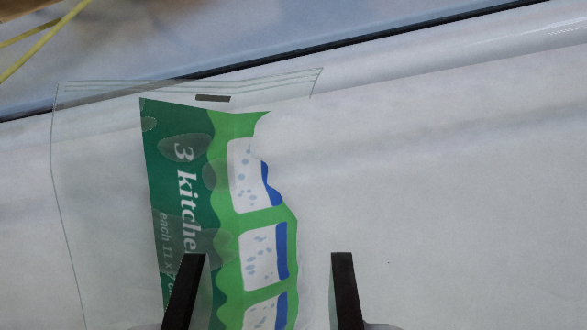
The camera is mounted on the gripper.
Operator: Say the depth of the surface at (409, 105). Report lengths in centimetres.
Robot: 16.5 cm
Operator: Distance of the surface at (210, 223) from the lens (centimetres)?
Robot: 17.6 cm
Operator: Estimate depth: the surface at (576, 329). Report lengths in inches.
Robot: 8.6 in
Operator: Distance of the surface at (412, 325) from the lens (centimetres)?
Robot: 21.6 cm
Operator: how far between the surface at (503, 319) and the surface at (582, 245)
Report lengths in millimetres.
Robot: 46 mm
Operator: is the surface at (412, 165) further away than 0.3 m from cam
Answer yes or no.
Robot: No
